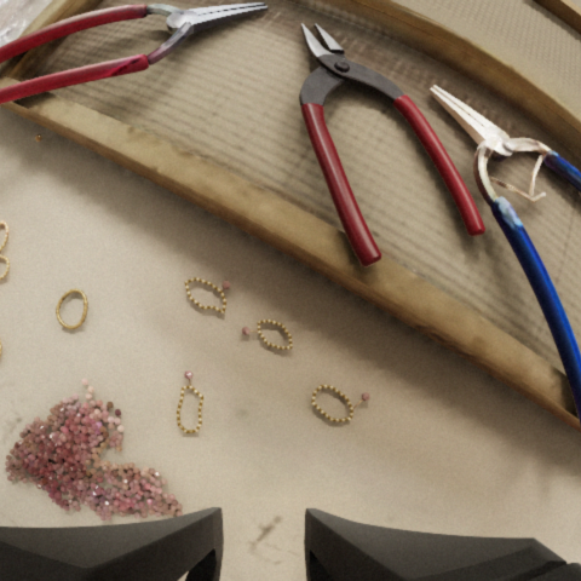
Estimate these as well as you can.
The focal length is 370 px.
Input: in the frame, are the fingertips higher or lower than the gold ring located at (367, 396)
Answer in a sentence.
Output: In the frame, the fingertips appear lower than the gold ring located at (367, 396).
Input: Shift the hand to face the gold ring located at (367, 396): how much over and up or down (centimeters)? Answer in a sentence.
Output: Move the gripper 4 cm to the right and 3 cm up.
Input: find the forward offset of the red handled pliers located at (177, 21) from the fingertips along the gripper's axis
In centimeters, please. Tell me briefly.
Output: 3 cm in the pointing direction.
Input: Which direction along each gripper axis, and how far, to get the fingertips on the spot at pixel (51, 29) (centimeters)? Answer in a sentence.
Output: The spot at pixel (51, 29) is 11 cm to the left, 21 cm up and 2 cm forward.
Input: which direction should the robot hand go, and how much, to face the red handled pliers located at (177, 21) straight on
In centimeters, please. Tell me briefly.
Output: Just 4 cm to the left and 20 cm up.
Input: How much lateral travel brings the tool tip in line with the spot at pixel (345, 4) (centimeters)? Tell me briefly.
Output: 4 cm to the right, approximately.
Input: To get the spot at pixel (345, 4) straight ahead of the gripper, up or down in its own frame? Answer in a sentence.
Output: For pointing at the spot at pixel (345, 4), the required vertical shift in the end effector's frame is up.
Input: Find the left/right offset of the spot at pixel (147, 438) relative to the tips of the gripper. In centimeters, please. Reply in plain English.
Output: 5 cm to the left to line up with the spot at pixel (147, 438).
